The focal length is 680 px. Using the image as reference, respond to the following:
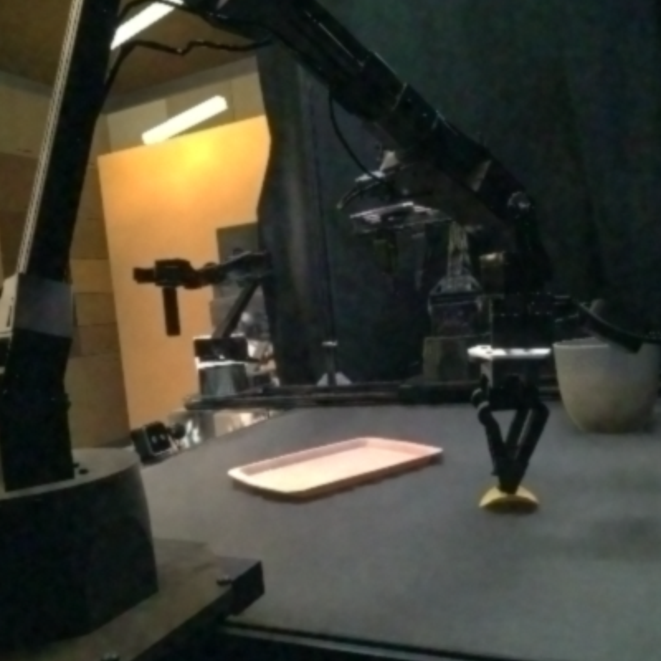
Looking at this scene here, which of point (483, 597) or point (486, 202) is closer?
point (483, 597)

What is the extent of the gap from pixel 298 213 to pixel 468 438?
0.850 m

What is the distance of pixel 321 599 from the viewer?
0.438m

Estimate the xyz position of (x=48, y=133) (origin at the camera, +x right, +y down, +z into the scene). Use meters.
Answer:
(-0.161, -0.112, 0.393)

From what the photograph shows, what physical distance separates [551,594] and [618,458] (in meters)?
0.346

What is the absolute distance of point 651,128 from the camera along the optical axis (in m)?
1.204

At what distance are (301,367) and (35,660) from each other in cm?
127.2

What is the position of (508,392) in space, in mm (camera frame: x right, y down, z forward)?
(138, 49, 532)

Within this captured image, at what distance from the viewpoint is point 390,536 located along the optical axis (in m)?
0.544

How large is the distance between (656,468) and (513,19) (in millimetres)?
993

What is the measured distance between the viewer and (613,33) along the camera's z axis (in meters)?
1.216

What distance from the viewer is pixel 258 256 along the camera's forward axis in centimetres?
158.5

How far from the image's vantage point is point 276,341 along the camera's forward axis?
162.6 cm

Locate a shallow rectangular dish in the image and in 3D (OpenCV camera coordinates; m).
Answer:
(308, 466), at (-0.026, 0.162, 0.802)

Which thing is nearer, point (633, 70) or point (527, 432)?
point (527, 432)

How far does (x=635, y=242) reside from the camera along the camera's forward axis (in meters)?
1.224

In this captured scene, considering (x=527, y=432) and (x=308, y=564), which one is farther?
(x=527, y=432)

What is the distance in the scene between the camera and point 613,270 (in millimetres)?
1242
